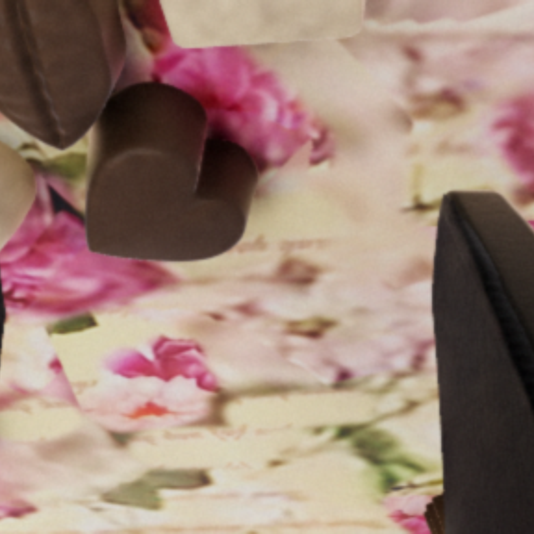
**In the image from the wrist camera, what shift lines the gripper up on pixel (x=69, y=523)? Answer in a sentence.**
You point straight at pixel (x=69, y=523) after moving 2 in to the left and 5 in down.

**What forward advance puts the fingertips level with the dark heart chocolate at (x=132, y=182)? Answer in a sentence.**
Along the gripper's pointing direction, the dark heart chocolate at (x=132, y=182) lies ahead of the fingertips by 2 in.

**Is the dark heart chocolate at (x=132, y=182) sitting left or right of the fingertips? Answer in a sentence.**
The dark heart chocolate at (x=132, y=182) is positioned to the gripper's left.

**Looking at this photo, what's the depth of pixel (x=69, y=523)? Tell me briefly.**
The distance between the lens and pixel (x=69, y=523) is 9 in.

